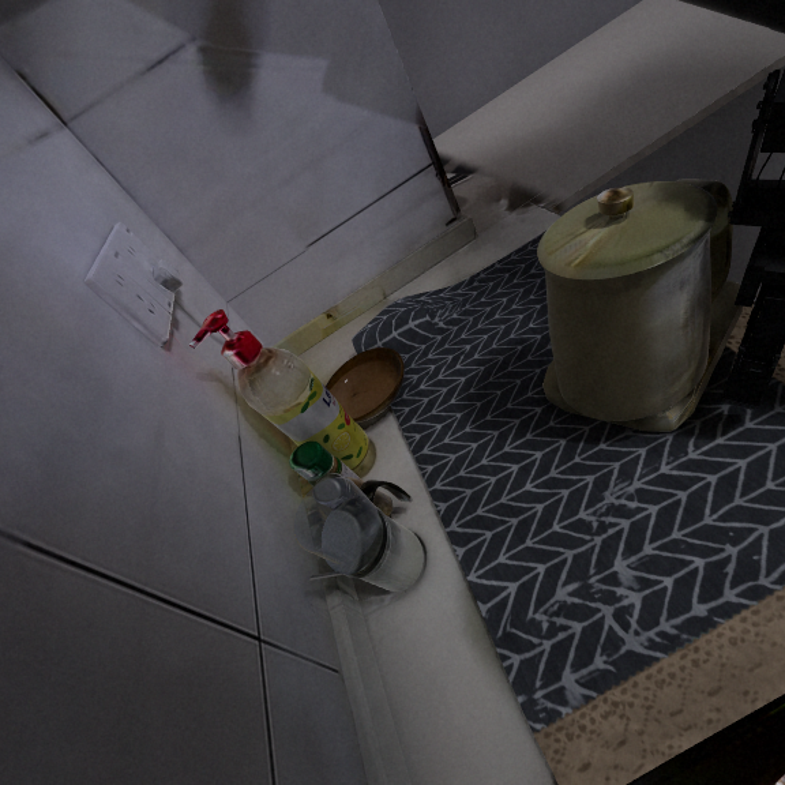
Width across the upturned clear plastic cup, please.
Approx. 0.078 meters
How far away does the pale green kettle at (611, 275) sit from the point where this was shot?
Approx. 0.328 meters
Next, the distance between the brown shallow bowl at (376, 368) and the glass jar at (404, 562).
Approx. 0.342 meters
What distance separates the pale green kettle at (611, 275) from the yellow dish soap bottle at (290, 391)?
Approx. 0.323 meters
